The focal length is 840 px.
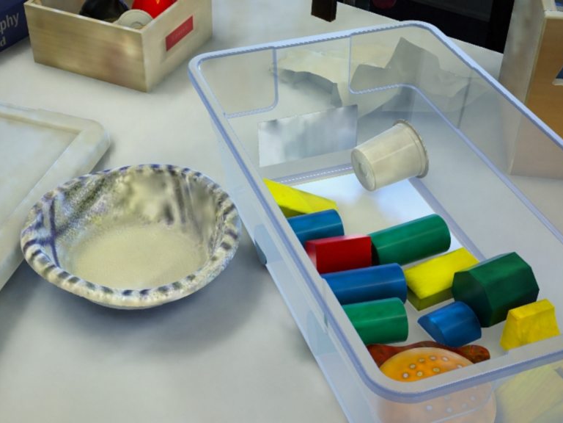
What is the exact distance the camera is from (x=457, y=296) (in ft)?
1.851

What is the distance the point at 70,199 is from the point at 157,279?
0.292 ft

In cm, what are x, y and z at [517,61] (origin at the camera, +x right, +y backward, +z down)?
(19.6, -70.2, -12.4)

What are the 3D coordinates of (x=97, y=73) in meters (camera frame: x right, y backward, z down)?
(-0.176, -0.802, -0.131)

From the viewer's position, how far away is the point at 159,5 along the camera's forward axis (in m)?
0.824

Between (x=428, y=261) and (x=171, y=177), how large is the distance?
199mm

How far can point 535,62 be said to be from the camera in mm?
633

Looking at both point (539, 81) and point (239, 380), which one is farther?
point (539, 81)

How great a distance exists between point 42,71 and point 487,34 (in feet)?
4.223

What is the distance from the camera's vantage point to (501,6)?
71.70 inches

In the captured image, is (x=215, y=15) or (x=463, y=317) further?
(x=215, y=15)

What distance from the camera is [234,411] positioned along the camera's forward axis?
0.507m

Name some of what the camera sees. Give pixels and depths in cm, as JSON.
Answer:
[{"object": "small wooden box", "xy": [184, 20], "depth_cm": 81.6}, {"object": "patterned bowl", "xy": [173, 220], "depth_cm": 63.5}, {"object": "white cup", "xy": [385, 168], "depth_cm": 64.9}, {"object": "dark green block", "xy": [490, 298], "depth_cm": 53.5}]

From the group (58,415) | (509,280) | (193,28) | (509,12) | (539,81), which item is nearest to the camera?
(58,415)

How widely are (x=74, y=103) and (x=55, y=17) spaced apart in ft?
0.277

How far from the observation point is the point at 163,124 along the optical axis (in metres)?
0.749

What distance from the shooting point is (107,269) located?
59.8 centimetres

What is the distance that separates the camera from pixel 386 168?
2.129 feet
